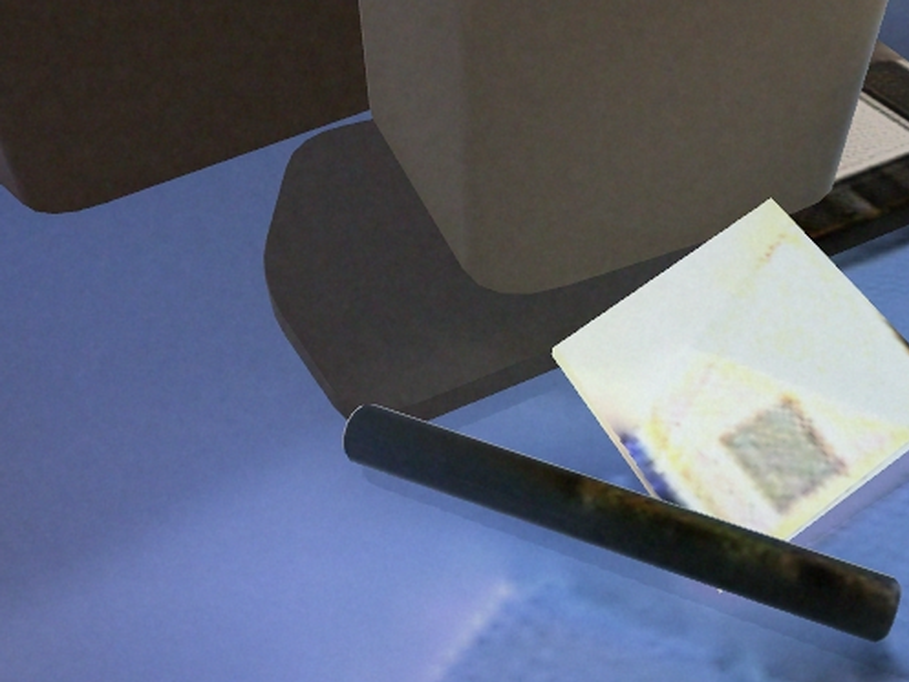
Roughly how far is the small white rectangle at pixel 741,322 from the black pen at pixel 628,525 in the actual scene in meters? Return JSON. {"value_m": 0.077}
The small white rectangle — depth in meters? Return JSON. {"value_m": 0.268}
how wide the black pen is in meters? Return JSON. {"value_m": 0.014}
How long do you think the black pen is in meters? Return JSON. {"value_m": 0.130}
